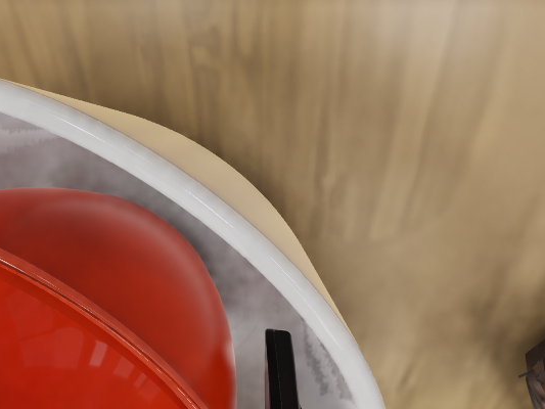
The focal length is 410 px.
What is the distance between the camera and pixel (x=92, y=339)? 15.3 cm
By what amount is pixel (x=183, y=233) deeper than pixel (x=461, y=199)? 2.7 cm
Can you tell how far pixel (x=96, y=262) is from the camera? 7.7 cm
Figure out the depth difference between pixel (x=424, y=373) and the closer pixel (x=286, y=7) 5.1 cm
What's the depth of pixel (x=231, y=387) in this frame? 9.6 cm
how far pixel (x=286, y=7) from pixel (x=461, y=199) 5.9 cm
